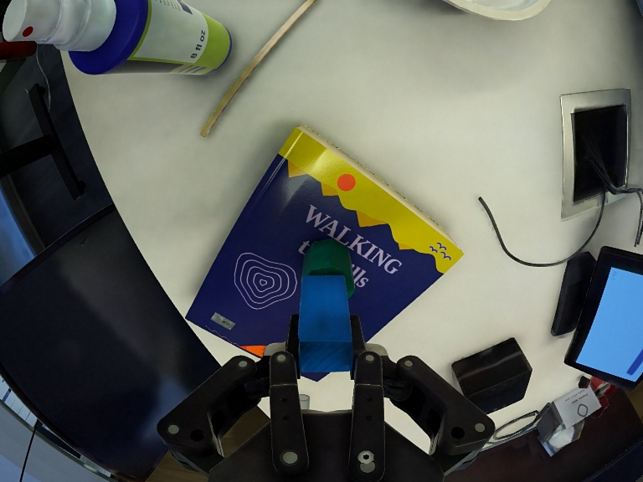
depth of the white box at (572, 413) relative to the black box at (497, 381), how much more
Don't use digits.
Six inches.
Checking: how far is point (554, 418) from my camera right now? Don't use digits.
Twenty-one inches.
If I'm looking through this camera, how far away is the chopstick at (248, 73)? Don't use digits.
Eight inches.
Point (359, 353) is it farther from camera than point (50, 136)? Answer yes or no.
No.
